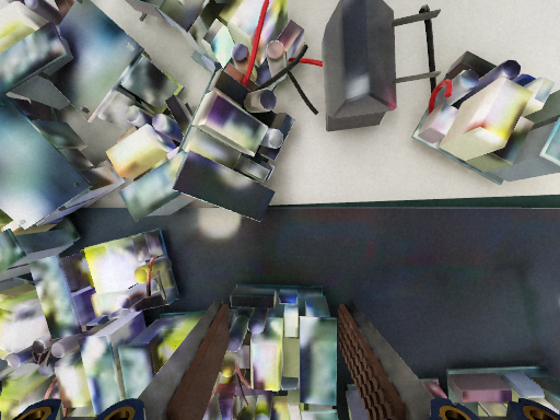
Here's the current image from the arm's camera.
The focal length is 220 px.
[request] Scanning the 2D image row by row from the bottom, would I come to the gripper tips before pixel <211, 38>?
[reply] yes
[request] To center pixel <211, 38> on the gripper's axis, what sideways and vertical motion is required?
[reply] left: 3.5 cm and up: 14.0 cm
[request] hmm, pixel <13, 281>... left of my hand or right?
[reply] left
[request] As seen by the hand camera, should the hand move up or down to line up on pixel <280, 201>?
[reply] up
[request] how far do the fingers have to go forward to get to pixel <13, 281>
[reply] 3.4 cm
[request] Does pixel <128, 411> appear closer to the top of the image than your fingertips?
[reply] no
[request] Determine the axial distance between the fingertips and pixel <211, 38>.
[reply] 0.5 cm
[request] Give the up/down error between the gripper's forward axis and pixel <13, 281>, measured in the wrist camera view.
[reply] up: 0.6 cm
